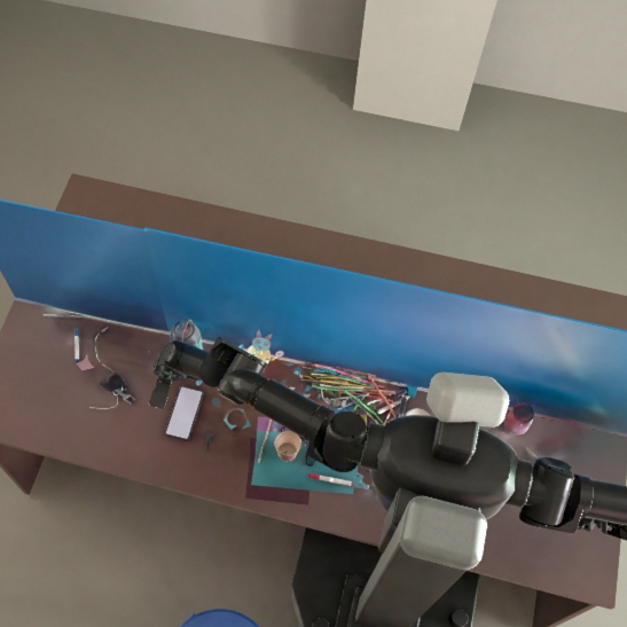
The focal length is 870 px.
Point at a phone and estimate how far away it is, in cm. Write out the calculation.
Position in the image: (181, 428)
Edge pixels: (176, 438), (192, 388)
Size in pixels = √((192 − 176)² + (438 − 388)²) = 52 px
True size ≈ 16.3 cm
Depth = focal length × true size ÷ size in pixels = 870 × 16.3 ÷ 52 = 272.7 cm
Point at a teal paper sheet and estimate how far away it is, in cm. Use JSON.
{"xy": [272, 477], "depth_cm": 251.0}
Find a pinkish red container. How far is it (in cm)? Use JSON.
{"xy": [519, 422], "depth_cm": 248.4}
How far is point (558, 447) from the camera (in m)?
2.532
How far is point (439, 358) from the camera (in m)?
2.420
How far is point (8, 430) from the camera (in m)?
2.594
